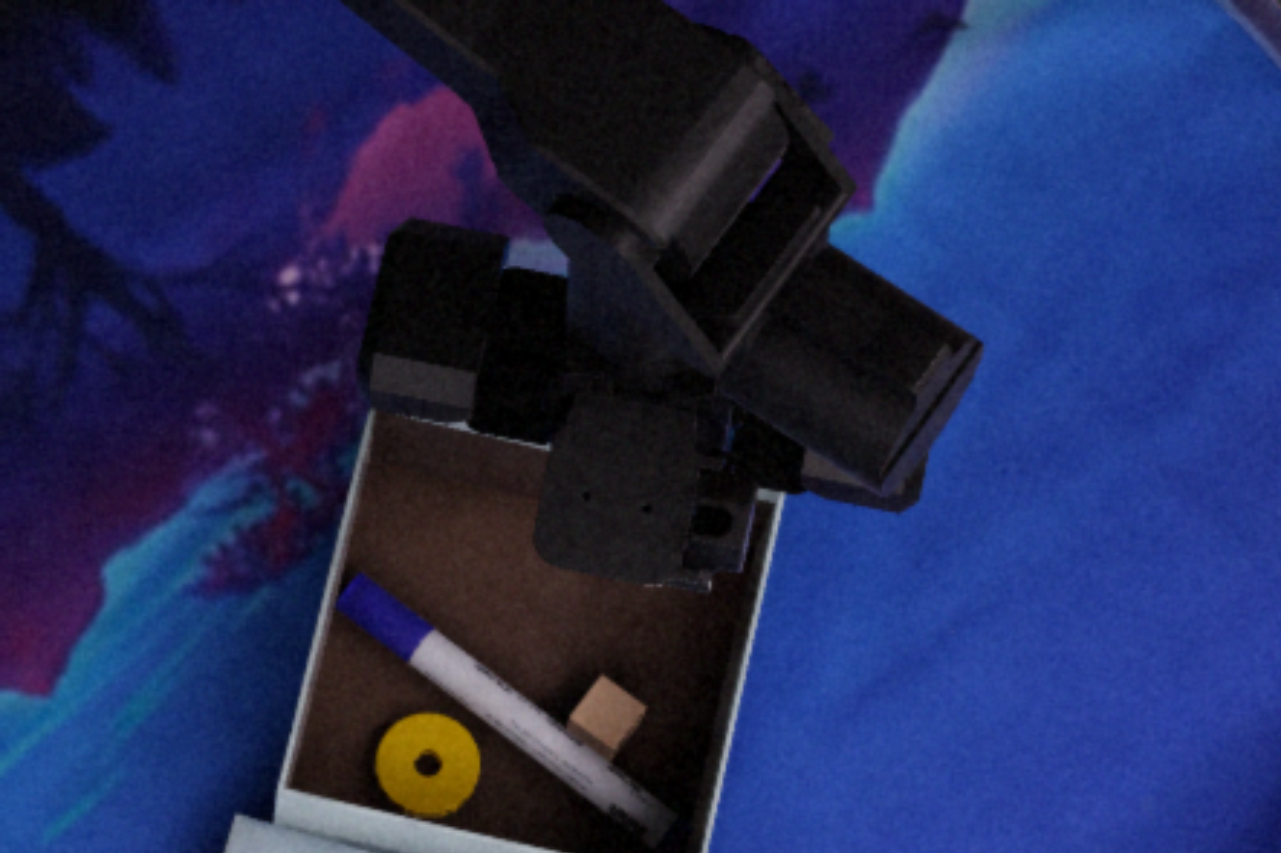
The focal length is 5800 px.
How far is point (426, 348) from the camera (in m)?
1.869
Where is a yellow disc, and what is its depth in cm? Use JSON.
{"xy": [464, 747], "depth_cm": 200.9}
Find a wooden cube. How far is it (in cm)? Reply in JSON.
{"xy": [614, 709], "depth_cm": 200.5}
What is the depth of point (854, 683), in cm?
204.0
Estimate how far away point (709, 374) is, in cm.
174.4
